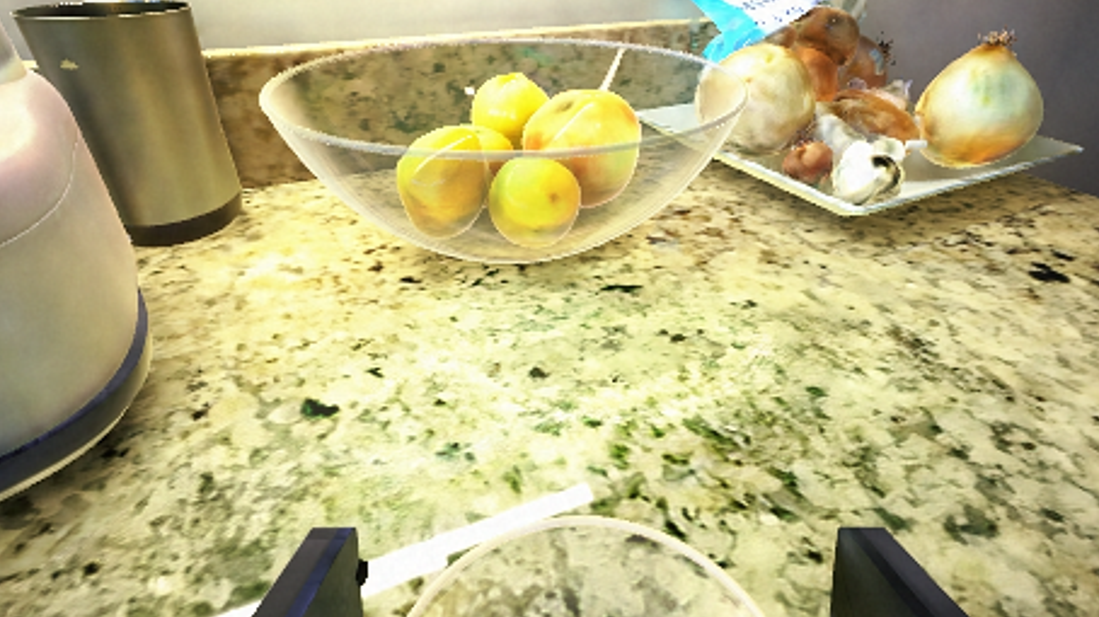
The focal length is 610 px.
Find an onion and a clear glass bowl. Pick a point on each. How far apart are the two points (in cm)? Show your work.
Onion: pixel (984, 95), depth ≈ 46.2 cm
Clear glass bowl: pixel (361, 105), depth ≈ 45.2 cm
Difference across the image ≈ 47.0 cm
Depth difference = 46.2 − 45.2 = 1.0 cm
Straight-line distance = √(difference across the image² + depth difference²) = √(47.0² + 1.0²) = 47.0 cm
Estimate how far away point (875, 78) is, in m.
0.598
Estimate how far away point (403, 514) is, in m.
0.233
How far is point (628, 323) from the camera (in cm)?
34.3
